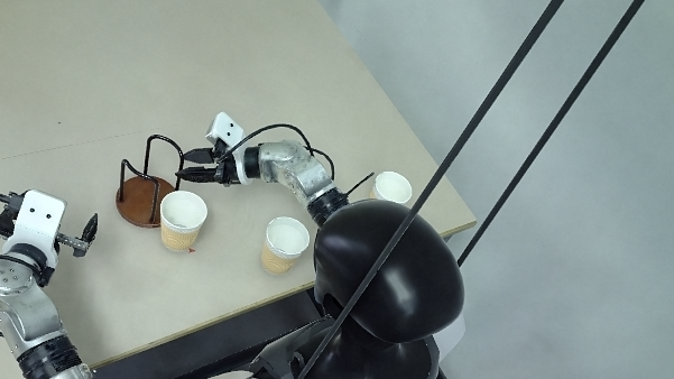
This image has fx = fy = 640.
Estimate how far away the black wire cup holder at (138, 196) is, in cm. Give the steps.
Physical size ≈ 10.0 cm
Edges: (120, 175), (179, 186)
Size in pixels = √((179 − 120)² + (186 − 175)²) = 60 px
Depth = focal length × physical size / size in pixels = 640 × 10.0 / 60 = 106.7 cm
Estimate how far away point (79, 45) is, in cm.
123.4
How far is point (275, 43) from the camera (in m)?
1.416
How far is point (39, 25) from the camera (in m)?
1.231
